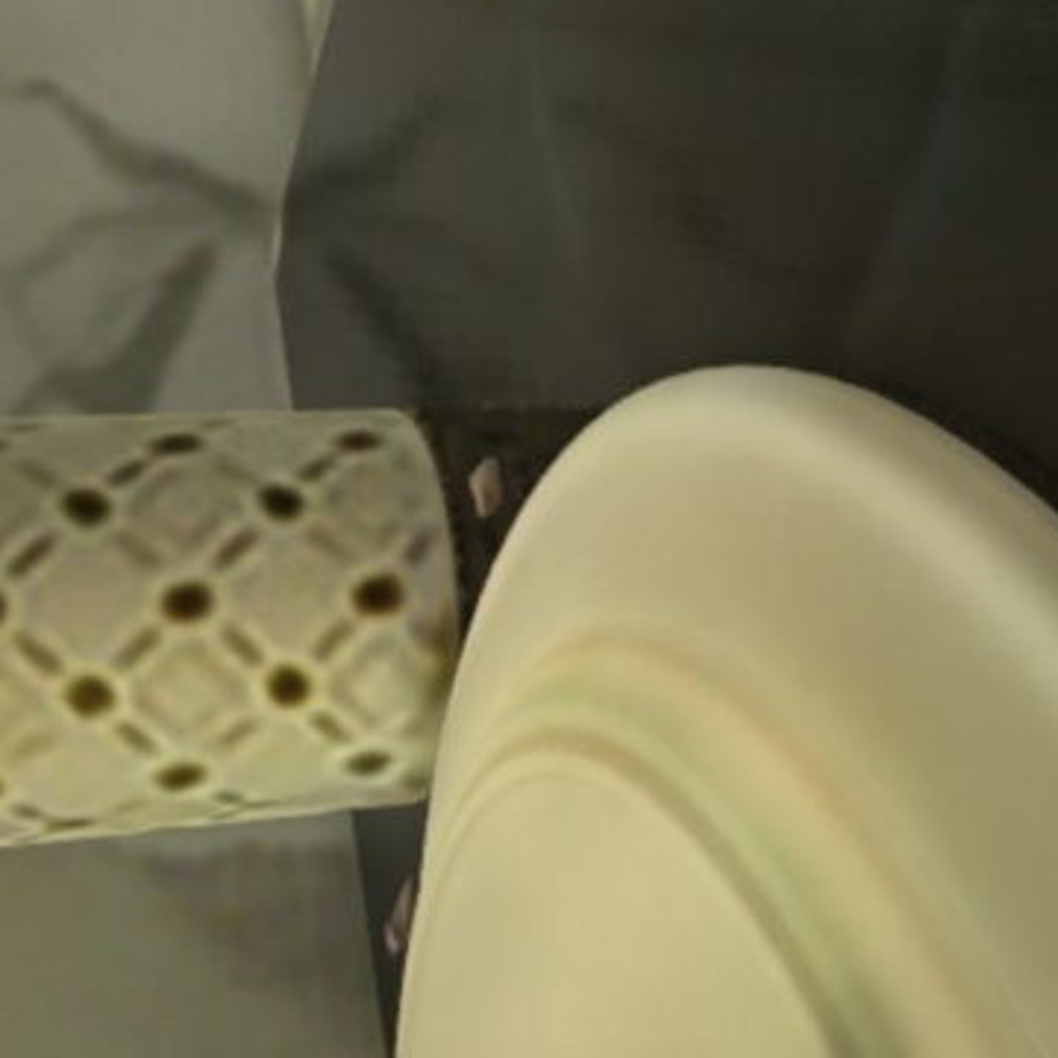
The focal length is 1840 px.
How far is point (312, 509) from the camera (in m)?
0.33
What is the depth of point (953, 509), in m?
0.17
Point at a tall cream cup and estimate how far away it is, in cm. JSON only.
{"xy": [92, 700], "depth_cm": 31.5}
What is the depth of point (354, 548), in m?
0.33
